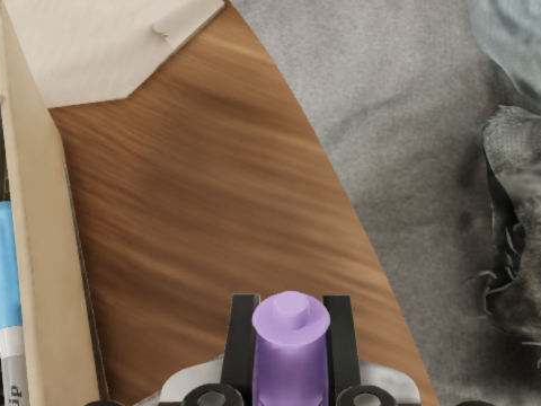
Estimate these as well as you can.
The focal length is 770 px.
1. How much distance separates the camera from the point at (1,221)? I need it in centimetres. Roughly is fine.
32cm
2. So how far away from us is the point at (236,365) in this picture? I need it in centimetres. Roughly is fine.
16cm
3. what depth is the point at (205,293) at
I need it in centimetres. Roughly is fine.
38cm
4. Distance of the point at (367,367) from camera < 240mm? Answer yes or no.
yes
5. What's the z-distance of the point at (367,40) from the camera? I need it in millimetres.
1063mm
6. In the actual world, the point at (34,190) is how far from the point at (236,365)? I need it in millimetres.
181mm
